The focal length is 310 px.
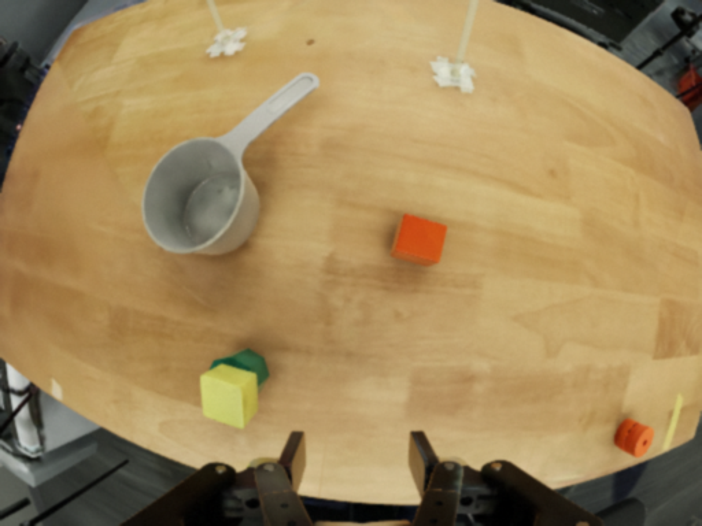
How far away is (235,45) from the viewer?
0.868 ft

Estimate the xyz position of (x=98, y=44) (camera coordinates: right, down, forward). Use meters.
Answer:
(-0.407, -0.352, 0.280)

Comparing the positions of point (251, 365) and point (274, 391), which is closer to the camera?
point (251, 365)

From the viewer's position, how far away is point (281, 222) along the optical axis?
0.808ft

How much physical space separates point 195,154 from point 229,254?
0.088 meters

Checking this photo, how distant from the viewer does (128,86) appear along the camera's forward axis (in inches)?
10.49

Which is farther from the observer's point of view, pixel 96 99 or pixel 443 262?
pixel 96 99

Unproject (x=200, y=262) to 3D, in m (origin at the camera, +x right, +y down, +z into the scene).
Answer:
(-0.130, -0.001, 0.244)

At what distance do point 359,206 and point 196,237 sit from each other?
144 millimetres

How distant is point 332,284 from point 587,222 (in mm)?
262

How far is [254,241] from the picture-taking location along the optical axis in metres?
0.245

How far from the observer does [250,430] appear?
0.751 feet

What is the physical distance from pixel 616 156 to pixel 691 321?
26.6 centimetres

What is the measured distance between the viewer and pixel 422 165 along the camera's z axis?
0.251 m

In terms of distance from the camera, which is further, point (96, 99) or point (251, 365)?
point (96, 99)

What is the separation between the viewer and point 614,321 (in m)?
0.235

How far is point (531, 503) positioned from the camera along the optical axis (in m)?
0.065
